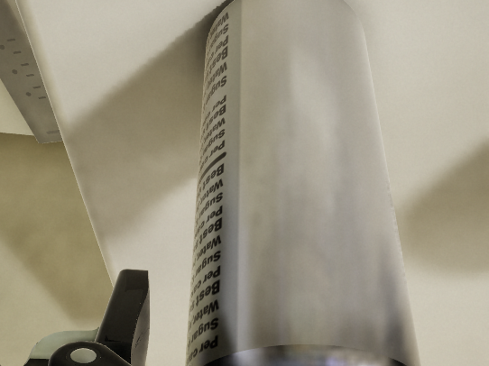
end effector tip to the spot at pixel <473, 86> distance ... 5.2 in.
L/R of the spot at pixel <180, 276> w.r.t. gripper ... Left.
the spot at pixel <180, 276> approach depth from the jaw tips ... 7.1 in.
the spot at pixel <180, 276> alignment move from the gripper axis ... 1.7 in to the left, 3.1 in down.
